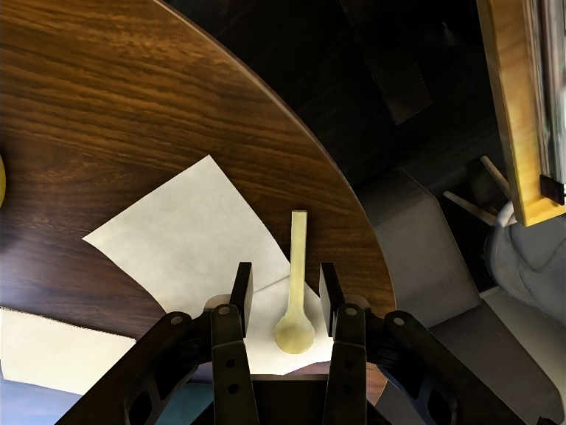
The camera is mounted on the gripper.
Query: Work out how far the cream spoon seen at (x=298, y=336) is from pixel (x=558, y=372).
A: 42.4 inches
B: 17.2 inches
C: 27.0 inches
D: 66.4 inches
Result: D
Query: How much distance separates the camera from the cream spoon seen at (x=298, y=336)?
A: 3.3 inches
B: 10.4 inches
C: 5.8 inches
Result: B
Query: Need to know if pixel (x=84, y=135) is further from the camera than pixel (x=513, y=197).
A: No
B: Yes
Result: A
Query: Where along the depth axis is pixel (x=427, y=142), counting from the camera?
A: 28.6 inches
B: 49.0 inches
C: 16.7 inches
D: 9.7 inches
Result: B
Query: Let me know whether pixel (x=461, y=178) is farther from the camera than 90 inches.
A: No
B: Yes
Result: A
